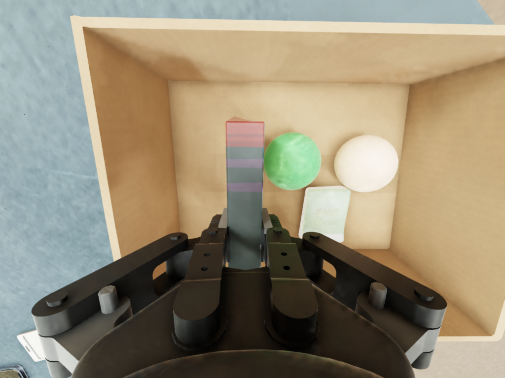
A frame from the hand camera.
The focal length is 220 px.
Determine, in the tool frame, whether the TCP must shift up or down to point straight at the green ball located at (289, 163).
up

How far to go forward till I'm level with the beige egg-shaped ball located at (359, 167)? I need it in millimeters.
69

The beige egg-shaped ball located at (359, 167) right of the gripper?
yep

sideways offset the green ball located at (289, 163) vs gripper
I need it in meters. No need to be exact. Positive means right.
0.04

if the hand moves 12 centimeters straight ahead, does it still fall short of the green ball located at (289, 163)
nope

